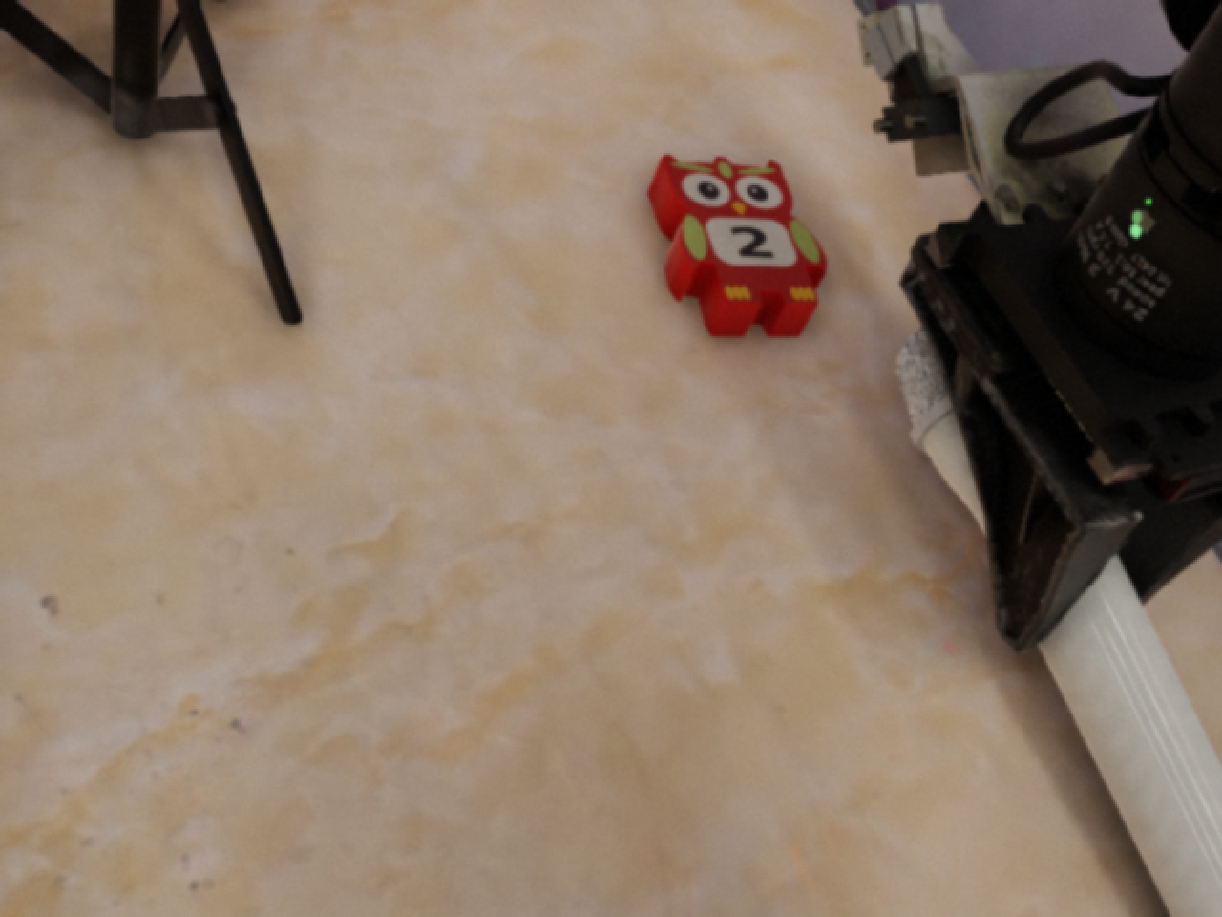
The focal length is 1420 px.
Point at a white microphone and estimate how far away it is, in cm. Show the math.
Pixel: (1133, 761)
Edge pixels: (1105, 784), (1206, 734)
Apparent span = √((1206 − 1105)² + (784 − 734)²) = 113 px
Actual span ≈ 3.3 cm
Depth = focal length × actual span ÷ apparent span = 1420 × 3.3 ÷ 113 = 41.5 cm
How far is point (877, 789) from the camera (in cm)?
41.4
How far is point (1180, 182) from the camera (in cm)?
34.4
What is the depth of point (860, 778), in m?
0.414
